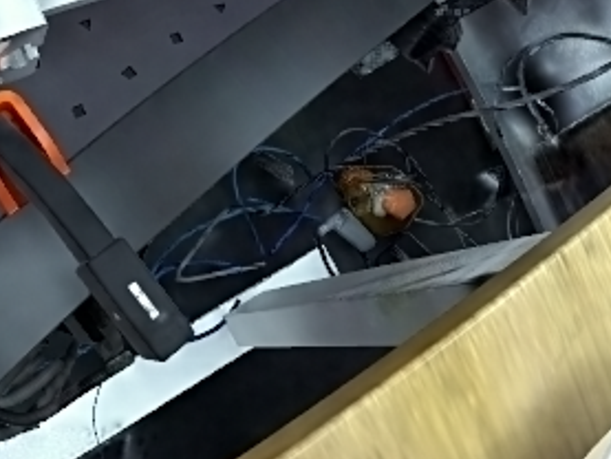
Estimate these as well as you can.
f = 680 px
how far away is the spot at column 598, row 400 from the camera in this shot
A rough figure will do. Answer in a sentence. Answer: The distance between the lens and the spot at column 598, row 400 is 26 cm.
Please report the distance between the lens and the spot at column 431, row 239. A rough figure will do. Answer in a sentence. Answer: The camera sees the spot at column 431, row 239 at a depth of 120 cm.
Measure the straight-line distance from the spot at column 598, row 5 to the spot at column 47, row 95. A rough figure will do. Answer in a sentence. Answer: The spot at column 47, row 95 lies at a distance from the spot at column 598, row 5 of about 158 cm.
the camera and the spot at column 391, row 243 more than 200 cm apart? Answer: no
need distance the spot at column 431, row 239 to the spot at column 598, row 400
A rough figure will do. Answer in a sentence. Answer: The Euclidean distance from the spot at column 431, row 239 to the spot at column 598, row 400 measures 95 cm.
